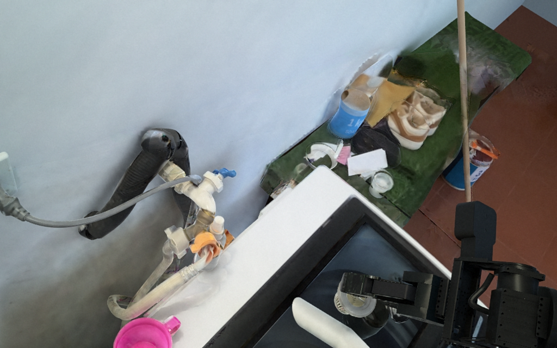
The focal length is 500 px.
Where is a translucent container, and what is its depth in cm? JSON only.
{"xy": [384, 185], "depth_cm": 146.4}
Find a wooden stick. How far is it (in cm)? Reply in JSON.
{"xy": [463, 36], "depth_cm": 162.5}
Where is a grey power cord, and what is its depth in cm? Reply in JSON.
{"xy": [13, 205], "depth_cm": 58.6}
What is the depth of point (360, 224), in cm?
100.1
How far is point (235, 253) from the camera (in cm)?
89.3
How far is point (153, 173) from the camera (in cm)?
80.3
